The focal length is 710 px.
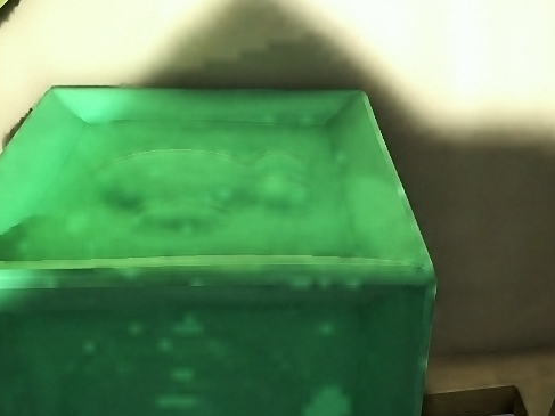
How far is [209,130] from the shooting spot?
0.108 metres

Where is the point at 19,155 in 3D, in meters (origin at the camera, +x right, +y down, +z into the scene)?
(-0.035, -0.007, 0.095)

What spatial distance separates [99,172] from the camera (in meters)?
0.094

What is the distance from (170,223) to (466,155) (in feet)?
0.200

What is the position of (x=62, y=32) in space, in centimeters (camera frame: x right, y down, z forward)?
(-3.4, -2.8, 11.1)

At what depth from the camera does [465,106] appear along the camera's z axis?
0.388 feet

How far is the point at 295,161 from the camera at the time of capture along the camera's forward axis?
99 millimetres

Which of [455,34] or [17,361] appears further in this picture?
[455,34]

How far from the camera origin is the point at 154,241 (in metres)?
0.082

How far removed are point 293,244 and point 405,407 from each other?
0.023 metres

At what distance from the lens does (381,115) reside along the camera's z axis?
0.391 ft

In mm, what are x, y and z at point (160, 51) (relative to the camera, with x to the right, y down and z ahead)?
(-19, -25, 113)

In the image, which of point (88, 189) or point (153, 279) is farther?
point (88, 189)

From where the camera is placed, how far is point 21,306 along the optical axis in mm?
75

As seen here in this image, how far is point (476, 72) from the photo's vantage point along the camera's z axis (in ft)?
0.378

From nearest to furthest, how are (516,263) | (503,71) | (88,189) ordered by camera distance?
(88,189) < (503,71) < (516,263)

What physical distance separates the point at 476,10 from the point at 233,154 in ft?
0.147

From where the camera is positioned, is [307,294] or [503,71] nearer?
[307,294]

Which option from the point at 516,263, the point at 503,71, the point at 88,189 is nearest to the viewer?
the point at 88,189

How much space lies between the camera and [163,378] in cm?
8.2

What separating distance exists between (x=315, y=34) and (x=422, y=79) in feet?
0.063

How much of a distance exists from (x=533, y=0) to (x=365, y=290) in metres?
0.062

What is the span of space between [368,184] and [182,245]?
2.6 cm
